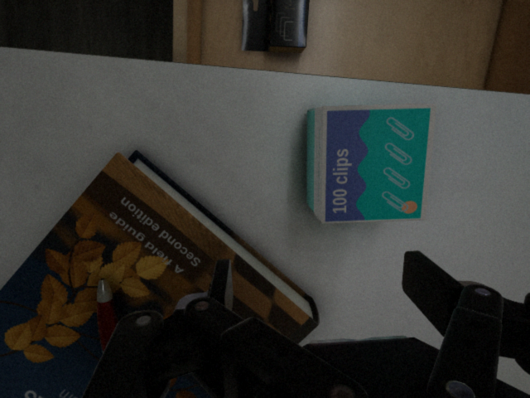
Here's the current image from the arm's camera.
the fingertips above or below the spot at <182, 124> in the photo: below
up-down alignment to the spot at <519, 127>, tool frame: up 2.7 inches
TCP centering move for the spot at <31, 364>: left 7.8 inches, down 4.1 inches
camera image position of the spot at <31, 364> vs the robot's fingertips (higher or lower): lower
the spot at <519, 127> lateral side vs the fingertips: right
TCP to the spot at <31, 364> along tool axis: 2.0 inches
